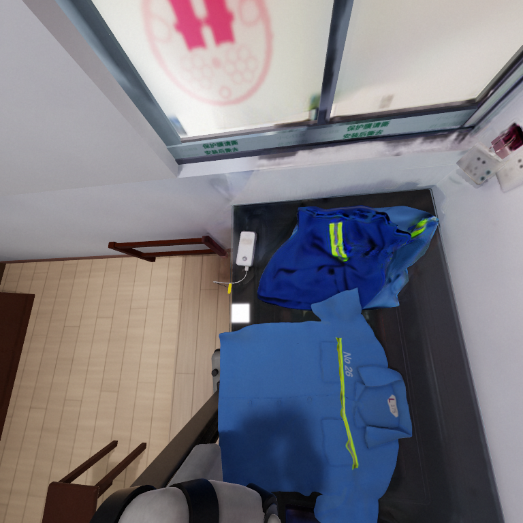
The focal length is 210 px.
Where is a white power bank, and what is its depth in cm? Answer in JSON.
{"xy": [244, 238], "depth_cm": 90.7}
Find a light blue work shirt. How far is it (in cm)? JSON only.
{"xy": [274, 416], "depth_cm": 76.0}
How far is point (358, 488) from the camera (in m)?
0.677
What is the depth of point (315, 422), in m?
0.737
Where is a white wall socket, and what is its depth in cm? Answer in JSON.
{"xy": [473, 164], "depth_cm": 62.2}
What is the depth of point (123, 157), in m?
0.674
